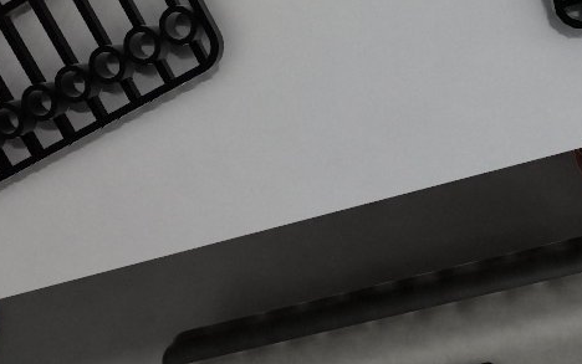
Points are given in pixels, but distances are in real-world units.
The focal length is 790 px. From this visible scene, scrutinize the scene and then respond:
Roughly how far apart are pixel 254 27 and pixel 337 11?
30 mm

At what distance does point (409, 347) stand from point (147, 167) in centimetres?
45.4

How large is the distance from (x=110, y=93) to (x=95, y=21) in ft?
0.088

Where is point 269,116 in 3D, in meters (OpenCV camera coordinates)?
(-0.008, -0.024, 0.286)

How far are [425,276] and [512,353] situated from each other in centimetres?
14.7

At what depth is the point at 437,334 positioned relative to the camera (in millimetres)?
693

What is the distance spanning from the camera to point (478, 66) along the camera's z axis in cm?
26.9

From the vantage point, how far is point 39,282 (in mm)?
318

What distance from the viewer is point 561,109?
10.52 inches

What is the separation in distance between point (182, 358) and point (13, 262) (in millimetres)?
530

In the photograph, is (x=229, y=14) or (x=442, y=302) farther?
(x=442, y=302)

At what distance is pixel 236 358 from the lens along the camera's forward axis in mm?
763

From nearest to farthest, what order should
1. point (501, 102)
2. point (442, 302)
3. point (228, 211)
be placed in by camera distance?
1. point (501, 102)
2. point (228, 211)
3. point (442, 302)

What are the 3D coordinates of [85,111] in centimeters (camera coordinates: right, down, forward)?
(-7.6, -2.6, 29.8)

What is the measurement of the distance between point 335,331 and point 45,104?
50.2 cm

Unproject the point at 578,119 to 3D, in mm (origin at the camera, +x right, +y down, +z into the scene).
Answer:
(100, -22, 267)

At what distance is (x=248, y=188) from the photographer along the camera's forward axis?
294 millimetres

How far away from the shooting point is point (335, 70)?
278 mm

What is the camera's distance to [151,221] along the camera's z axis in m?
0.304

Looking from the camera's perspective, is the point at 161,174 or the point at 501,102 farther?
the point at 161,174

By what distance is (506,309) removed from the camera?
2.246 feet

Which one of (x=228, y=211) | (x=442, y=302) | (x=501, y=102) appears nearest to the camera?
(x=501, y=102)

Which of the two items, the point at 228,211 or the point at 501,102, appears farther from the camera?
the point at 228,211
